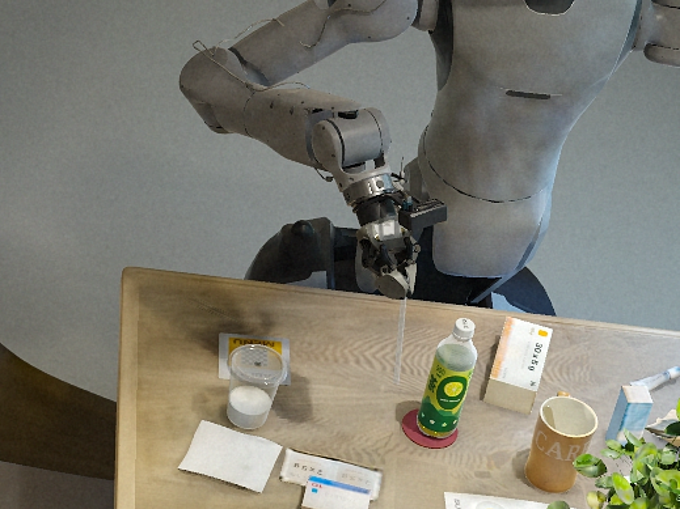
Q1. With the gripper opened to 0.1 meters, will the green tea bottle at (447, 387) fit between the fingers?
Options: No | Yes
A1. Yes

